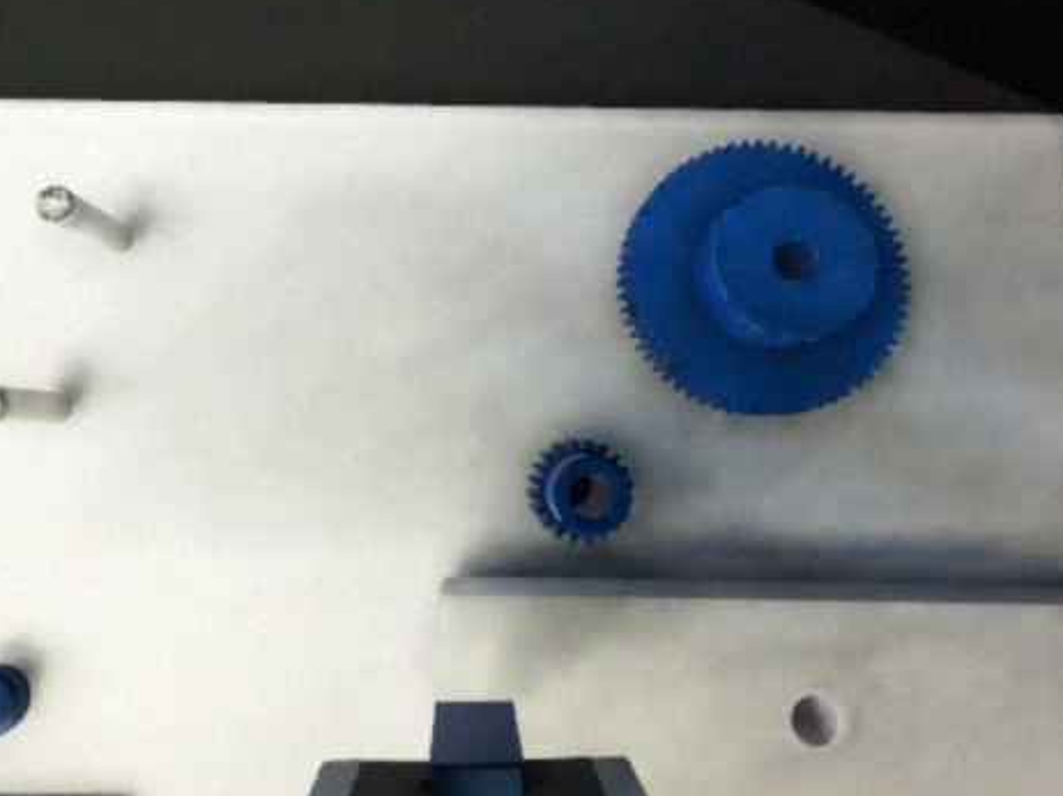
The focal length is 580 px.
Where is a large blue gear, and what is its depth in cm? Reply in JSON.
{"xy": [808, 261], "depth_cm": 11.9}
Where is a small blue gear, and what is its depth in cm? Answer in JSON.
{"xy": [613, 484], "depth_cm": 11.0}
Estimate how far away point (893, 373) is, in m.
0.134
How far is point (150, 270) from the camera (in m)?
0.138
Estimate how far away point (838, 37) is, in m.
0.152
